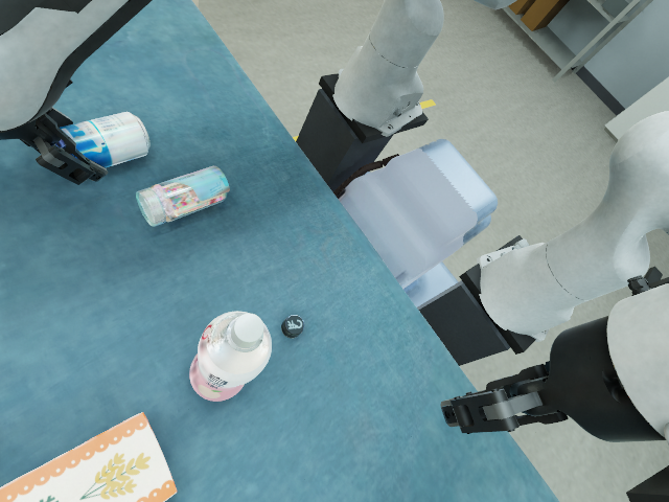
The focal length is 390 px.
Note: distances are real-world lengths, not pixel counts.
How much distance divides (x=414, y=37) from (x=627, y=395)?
62.3cm

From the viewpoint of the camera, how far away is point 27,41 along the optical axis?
23.7 centimetres

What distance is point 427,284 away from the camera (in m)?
1.292

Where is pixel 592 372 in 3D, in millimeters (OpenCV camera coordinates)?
(153, 72, 232)

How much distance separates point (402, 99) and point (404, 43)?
0.424 feet

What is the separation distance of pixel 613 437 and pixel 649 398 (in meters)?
0.055

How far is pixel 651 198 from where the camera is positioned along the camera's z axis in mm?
463

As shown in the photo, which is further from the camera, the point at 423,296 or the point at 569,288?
the point at 423,296

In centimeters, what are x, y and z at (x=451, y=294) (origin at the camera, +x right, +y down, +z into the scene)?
(22.7, 8.4, 75.7)

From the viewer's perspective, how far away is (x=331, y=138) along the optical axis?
2.808ft

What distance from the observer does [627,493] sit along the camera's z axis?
0.693ft

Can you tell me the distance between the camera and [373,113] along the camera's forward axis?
785mm

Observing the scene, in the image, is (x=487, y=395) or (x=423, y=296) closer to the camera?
(x=487, y=395)

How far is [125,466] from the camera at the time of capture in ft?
1.251

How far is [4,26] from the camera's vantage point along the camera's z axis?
8.89 inches

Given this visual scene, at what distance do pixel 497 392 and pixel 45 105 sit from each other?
0.377 metres

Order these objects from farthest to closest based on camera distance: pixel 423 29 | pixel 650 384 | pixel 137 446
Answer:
pixel 423 29 → pixel 137 446 → pixel 650 384
